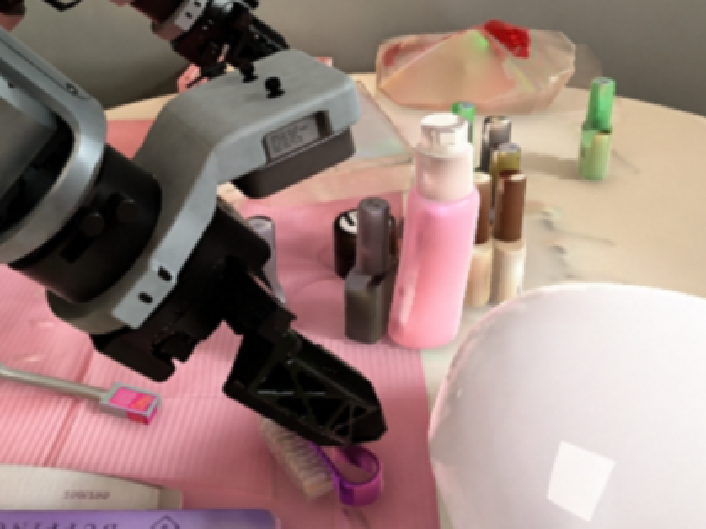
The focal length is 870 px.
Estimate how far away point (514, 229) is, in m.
0.45
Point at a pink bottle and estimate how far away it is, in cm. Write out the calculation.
Location: (445, 224)
Edges: (399, 260), (468, 270)
Size in pixels = √((468 − 399)² + (270 − 260)²) = 70 px
True size ≈ 3.3 cm
Depth = focal length × true size ÷ size in pixels = 870 × 3.3 ÷ 70 = 41.0 cm
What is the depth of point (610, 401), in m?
0.24
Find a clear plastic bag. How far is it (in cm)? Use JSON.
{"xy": [476, 64], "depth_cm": 69.8}
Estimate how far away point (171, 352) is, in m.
0.29
